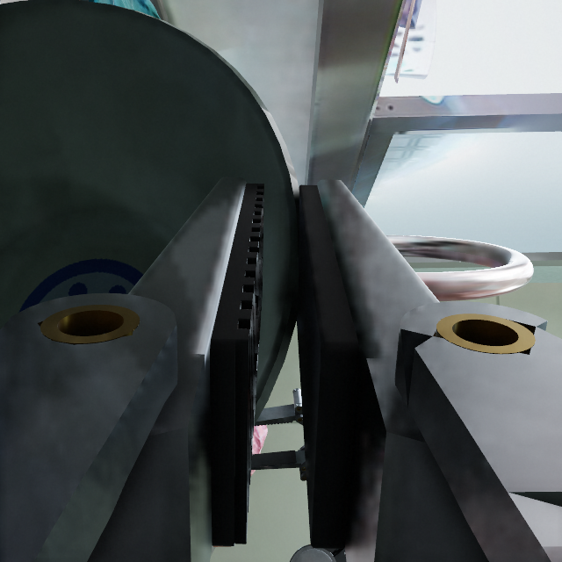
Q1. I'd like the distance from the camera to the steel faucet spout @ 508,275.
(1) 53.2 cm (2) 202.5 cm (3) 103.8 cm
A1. 1

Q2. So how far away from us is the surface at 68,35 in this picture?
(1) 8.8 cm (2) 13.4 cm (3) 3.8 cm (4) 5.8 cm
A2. 2

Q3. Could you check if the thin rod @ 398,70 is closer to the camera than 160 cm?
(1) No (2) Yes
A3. 2

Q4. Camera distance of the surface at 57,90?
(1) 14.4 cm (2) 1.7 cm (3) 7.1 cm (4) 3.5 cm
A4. 1

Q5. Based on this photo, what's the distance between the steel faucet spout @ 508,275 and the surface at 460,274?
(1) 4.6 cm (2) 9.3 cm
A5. 1

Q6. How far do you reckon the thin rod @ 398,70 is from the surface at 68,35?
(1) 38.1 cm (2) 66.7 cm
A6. 2

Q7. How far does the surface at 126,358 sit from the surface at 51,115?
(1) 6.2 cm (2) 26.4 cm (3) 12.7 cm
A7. 3

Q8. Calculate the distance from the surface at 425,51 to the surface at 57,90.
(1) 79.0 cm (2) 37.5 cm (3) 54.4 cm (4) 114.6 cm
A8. 1

